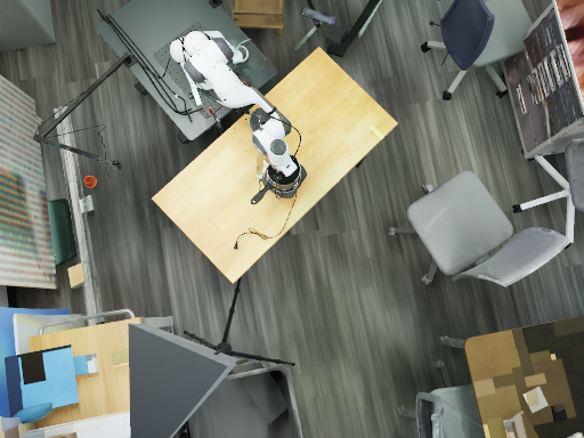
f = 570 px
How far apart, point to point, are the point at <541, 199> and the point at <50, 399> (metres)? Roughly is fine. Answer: 3.0 m.
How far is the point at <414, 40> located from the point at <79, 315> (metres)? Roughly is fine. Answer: 2.8 m.
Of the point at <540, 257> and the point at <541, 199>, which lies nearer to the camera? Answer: The point at <540, 257>.
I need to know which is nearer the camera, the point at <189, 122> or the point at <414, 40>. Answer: The point at <189, 122>.
